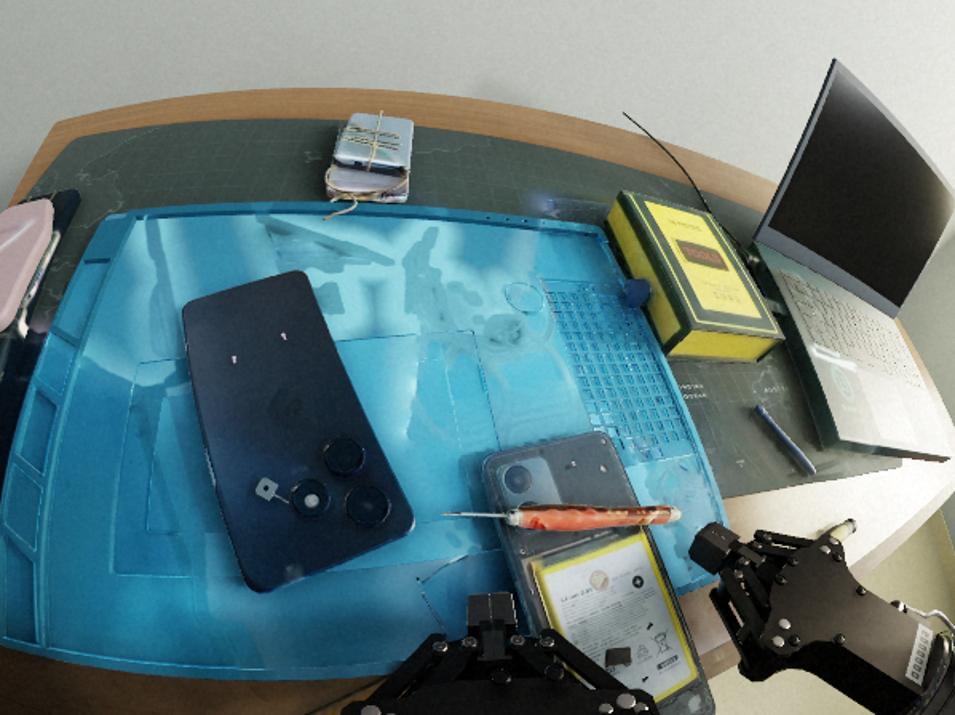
Along where the gripper points, the separation between its tips and the dark navy phone at <272, 396> is 5.4 centimeters.
Centering the claw on the pale lavender phone at <352, 182> means moving it 9.2 centimeters to the left and 19.3 centimeters up.
With respect to the gripper tips, the lateral displacement of the pale blue phone at <356, 147> is 9.5 centimeters to the left.
